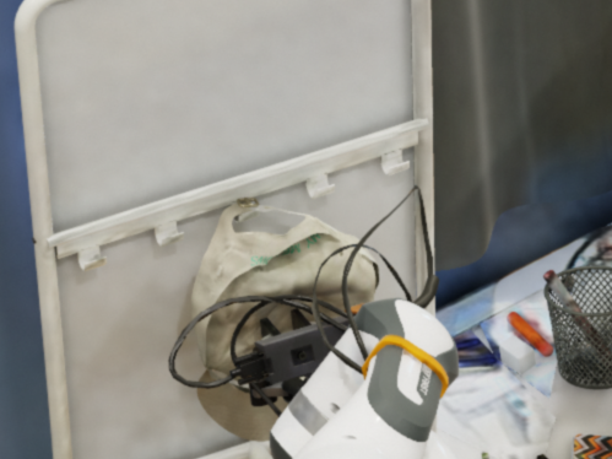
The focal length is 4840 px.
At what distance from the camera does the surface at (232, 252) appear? around 4.33 m
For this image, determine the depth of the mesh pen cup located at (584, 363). around 5.01 m
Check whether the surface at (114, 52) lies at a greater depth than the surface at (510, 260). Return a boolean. false
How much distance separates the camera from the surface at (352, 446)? around 3.82 m
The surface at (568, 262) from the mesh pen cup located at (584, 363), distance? around 0.23 m
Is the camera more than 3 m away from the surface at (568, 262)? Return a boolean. true
